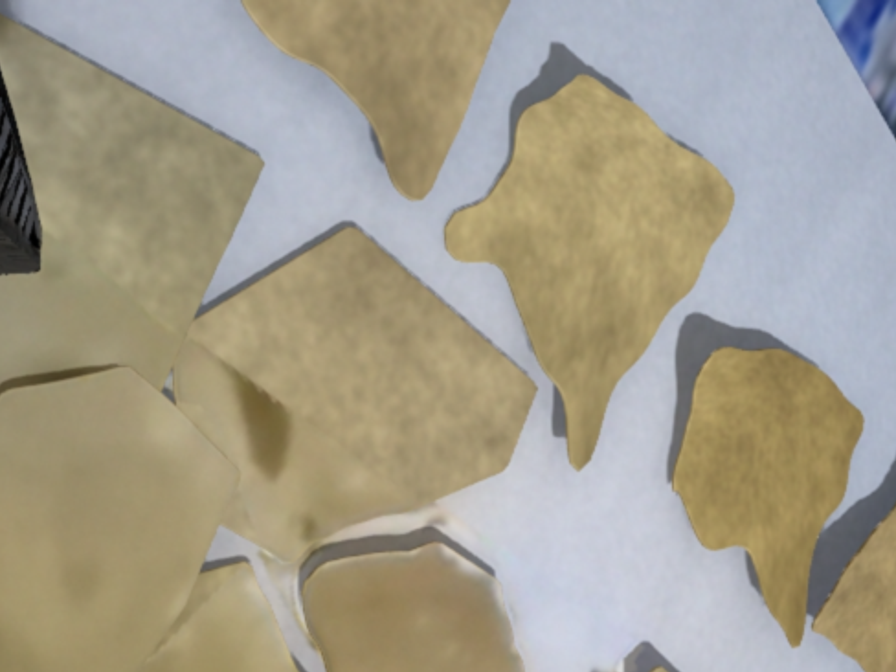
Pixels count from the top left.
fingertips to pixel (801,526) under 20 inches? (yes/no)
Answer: yes
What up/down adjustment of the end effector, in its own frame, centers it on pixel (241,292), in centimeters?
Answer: up by 6.2
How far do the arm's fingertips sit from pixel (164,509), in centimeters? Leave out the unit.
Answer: 9.1
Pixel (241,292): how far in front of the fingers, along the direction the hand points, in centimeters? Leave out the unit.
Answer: 10.0
